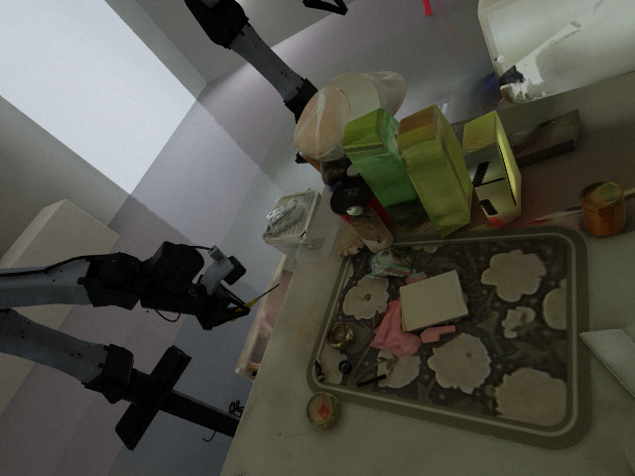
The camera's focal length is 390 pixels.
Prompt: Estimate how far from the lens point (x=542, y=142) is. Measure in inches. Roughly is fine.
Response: About 25 inches.

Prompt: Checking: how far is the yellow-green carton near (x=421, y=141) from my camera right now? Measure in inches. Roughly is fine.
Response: About 21 inches.

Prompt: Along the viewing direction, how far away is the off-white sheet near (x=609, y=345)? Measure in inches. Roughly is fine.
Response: About 17 inches.

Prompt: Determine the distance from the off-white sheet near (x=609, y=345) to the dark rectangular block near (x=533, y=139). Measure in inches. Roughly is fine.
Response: About 14 inches.

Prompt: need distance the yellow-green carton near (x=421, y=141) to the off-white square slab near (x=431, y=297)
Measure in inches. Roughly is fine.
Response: About 9 inches.

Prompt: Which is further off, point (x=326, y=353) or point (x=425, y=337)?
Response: Point (x=326, y=353).

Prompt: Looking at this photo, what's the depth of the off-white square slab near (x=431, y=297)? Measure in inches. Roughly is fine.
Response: About 23 inches.

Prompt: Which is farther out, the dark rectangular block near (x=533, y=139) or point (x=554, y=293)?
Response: The dark rectangular block near (x=533, y=139).

